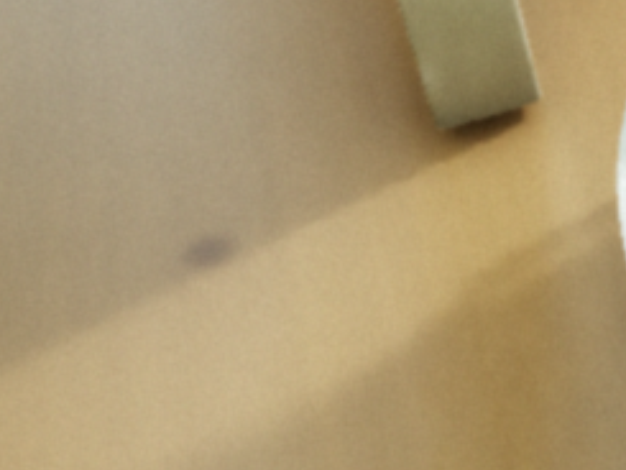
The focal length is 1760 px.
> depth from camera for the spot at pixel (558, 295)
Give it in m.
0.282 m
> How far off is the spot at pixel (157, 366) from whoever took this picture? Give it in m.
0.290 m
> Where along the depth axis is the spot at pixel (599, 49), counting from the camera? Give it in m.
0.327 m
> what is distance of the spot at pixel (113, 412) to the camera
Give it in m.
0.284 m
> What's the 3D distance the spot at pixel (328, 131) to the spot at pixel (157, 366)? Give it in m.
0.061 m
